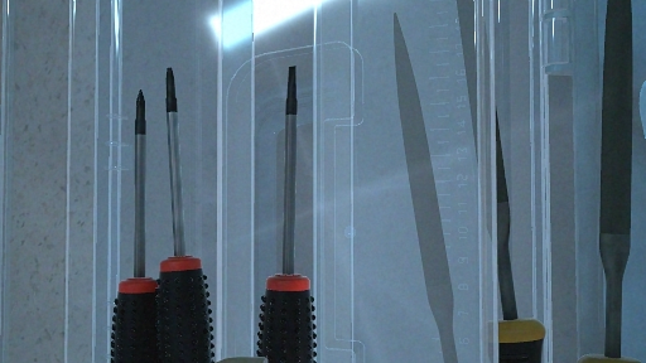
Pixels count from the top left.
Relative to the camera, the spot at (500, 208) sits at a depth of 178 mm.
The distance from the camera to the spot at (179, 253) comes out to 163 mm.
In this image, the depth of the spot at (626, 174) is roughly 169 mm.
